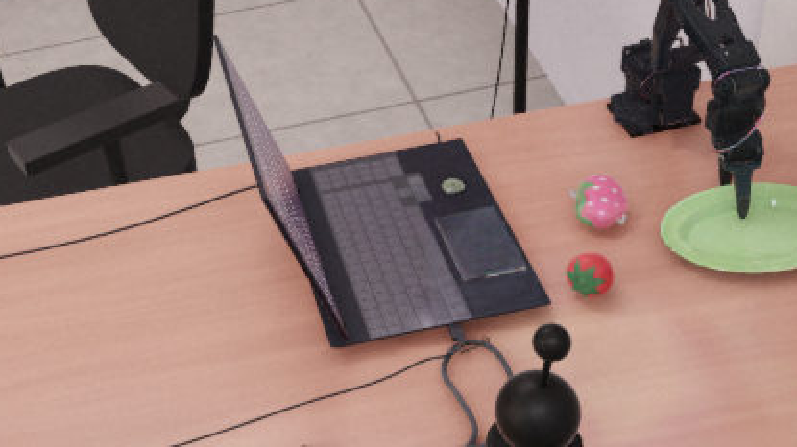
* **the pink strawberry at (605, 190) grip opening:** 0.06 meters.
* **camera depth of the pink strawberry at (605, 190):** 1.56 meters.
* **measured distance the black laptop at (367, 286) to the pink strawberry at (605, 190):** 0.32 meters.
